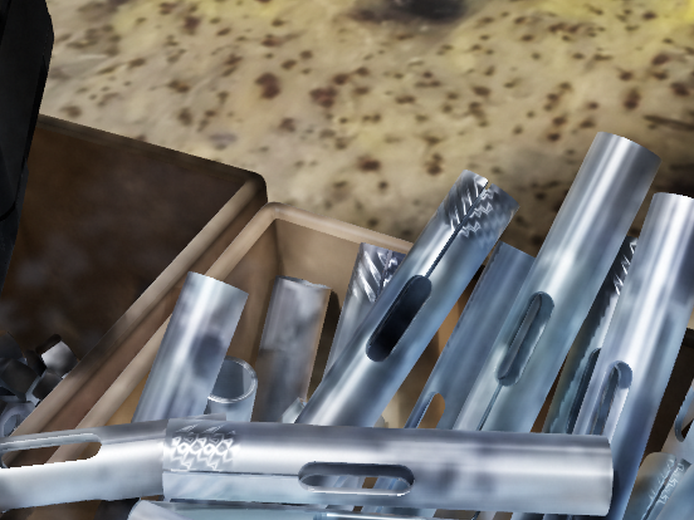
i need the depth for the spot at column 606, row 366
8.7in
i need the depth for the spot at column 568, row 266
8.9in
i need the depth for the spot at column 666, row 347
8.6in
